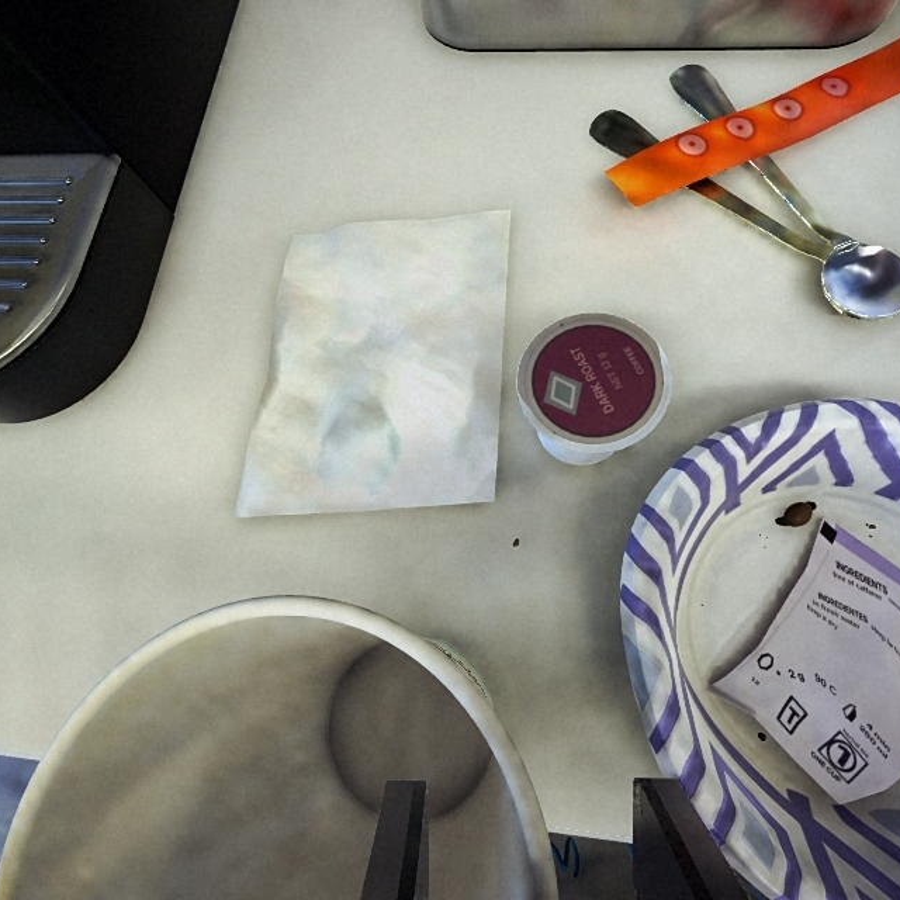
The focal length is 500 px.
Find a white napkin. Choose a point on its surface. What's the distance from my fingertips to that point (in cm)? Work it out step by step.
Where the fingertips would meet: at (531, 822), depth ≈ 9.0 cm
White napkin: at (415, 409), depth ≈ 21.7 cm
Forward = object depth - fingertip depth = 21.7 - 9.0 = 12.7 cm
Right of the fingertips ≈ -3.4 cm
Down from the fingertips ≈ -8.5 cm
Distance = √(forward² + right² + down²) = √(12.7² + (-3.4)² + (-8.5)²) = 15.7 cm
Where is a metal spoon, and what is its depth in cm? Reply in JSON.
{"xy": [859, 265], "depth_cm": 20.6}
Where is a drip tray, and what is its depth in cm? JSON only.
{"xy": [17, 239], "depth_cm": 21.3}
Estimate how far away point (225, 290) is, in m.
0.248
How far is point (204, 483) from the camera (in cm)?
22.1
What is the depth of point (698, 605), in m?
0.184
